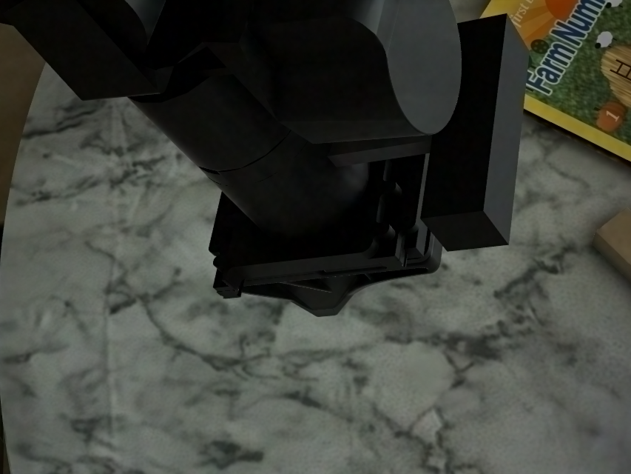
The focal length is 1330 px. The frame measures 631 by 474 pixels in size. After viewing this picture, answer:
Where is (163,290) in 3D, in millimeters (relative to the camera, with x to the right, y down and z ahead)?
(-84, 30, 736)

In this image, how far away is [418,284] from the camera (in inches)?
28.91

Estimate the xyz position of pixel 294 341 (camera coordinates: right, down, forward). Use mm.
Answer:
(-11, 56, 720)

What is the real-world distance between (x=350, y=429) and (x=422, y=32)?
0.292 meters

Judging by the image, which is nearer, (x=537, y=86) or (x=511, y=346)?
(x=511, y=346)

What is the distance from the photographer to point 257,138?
0.501 meters

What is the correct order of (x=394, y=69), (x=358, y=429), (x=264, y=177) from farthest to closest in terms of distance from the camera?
1. (x=358, y=429)
2. (x=264, y=177)
3. (x=394, y=69)

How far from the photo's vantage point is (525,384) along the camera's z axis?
70.5cm

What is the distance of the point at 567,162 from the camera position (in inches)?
30.31

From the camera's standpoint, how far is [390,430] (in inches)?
27.34

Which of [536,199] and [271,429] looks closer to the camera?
[271,429]

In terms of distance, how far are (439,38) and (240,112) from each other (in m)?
0.078

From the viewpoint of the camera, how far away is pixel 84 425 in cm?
69.9

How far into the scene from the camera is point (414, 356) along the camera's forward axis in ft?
2.343

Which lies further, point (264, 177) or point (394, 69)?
point (264, 177)

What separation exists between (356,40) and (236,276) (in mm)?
164

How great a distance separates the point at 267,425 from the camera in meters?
0.697

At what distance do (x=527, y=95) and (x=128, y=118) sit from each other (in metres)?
0.236

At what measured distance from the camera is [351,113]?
17.88 inches

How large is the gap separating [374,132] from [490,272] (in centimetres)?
29.1

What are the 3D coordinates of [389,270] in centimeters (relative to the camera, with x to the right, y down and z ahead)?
(3.1, 1.4, 55.9)

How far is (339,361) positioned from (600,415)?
140mm

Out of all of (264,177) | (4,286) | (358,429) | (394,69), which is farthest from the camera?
(4,286)
